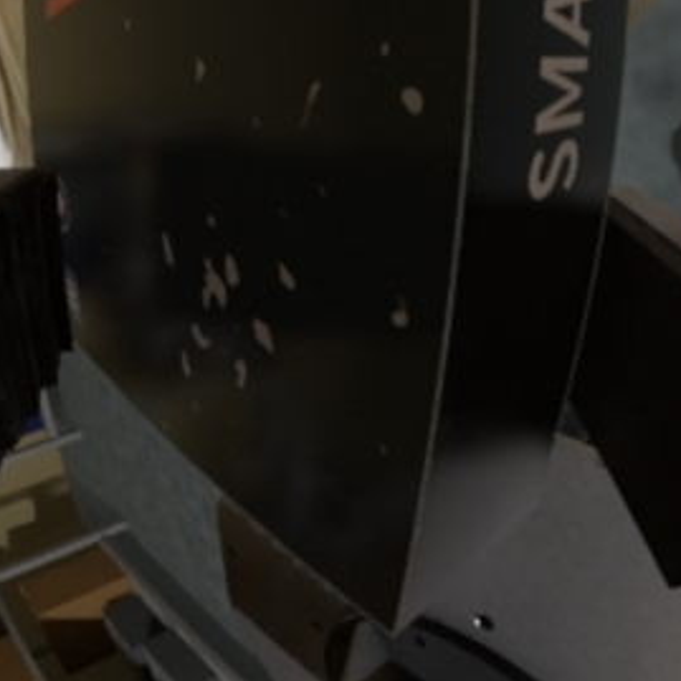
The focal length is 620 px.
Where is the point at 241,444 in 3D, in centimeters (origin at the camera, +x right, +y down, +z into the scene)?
(-1.2, 1.3, 7.4)

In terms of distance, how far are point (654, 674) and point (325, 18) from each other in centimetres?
30.6

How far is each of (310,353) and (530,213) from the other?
23 millimetres

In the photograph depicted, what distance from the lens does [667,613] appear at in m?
0.226

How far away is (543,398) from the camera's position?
6.6 cm

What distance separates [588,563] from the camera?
0.817 feet

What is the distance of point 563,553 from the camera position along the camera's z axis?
0.845ft

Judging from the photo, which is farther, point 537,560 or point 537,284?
point 537,560

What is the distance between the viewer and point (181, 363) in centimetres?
8.0

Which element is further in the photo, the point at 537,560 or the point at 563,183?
the point at 537,560

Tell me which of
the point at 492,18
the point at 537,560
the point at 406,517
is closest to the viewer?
the point at 492,18

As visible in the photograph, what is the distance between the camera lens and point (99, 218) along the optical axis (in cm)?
8.6

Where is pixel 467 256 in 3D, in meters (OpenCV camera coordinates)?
(0.009, -0.006, 0.043)

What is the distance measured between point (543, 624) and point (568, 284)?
10.92 inches

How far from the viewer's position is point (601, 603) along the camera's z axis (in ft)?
0.821

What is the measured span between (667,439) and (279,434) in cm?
4.1

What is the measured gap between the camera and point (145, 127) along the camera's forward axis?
0.068 metres
